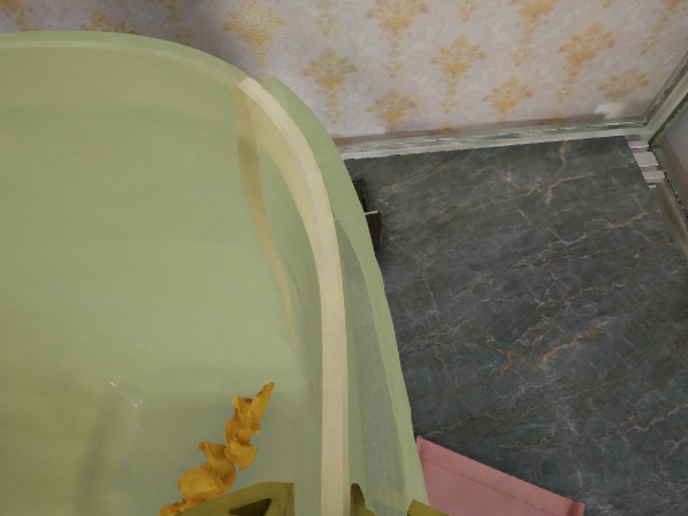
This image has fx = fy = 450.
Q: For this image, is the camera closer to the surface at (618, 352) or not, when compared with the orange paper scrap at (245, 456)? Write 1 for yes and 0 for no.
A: 0
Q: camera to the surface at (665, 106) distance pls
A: Maybe 55.1 cm.
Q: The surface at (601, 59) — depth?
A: About 51.0 cm.
